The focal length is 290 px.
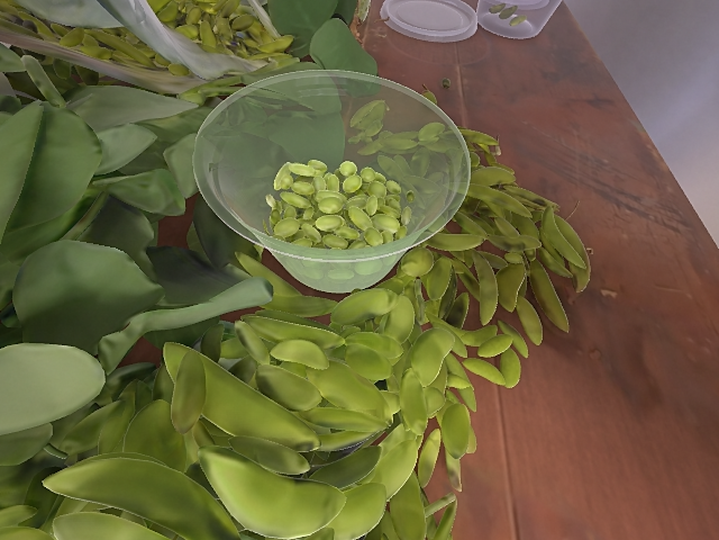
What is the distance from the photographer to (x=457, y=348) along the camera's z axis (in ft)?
0.474

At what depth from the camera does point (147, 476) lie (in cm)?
7.0

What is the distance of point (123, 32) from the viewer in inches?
8.17

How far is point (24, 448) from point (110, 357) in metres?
0.034

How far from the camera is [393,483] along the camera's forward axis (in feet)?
0.331

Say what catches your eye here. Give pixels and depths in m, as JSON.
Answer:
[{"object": "green pod", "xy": [485, 271], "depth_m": 0.153}, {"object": "yellow-green pod", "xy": [269, 421], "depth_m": 0.084}, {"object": "clear plastic bowl", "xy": [310, 124], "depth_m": 0.162}]

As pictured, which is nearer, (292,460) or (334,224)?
(292,460)

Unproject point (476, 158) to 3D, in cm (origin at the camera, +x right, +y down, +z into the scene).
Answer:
(8.1, -7.7, 19.6)

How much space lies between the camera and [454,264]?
17.4 cm

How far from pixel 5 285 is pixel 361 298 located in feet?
0.424

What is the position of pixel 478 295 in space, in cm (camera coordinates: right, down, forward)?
(6.9, 1.5, 16.7)

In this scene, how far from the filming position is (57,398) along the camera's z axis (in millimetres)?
76

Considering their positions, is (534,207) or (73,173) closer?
(73,173)

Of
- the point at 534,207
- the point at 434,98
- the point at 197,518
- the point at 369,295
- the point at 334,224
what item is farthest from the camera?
the point at 434,98

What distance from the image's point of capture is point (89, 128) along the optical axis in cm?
9.6

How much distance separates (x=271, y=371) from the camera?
95mm

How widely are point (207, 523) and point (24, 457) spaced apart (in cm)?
5.7

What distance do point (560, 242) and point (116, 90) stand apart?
240 millimetres
